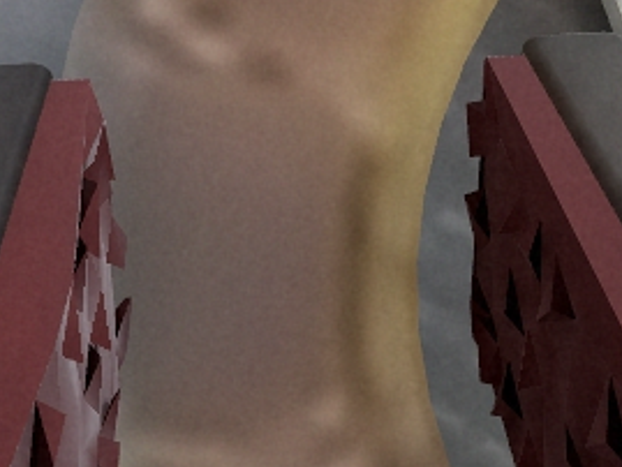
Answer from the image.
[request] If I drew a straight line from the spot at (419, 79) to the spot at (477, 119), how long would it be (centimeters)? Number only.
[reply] 0.5
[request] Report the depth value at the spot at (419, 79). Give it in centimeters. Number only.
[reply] 7.3
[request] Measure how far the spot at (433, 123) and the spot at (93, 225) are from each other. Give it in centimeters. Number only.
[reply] 2.1
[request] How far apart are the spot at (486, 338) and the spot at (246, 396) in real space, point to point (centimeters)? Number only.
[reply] 1.3
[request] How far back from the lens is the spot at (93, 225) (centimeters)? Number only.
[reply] 6.0
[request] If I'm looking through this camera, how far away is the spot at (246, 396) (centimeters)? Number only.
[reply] 7.3
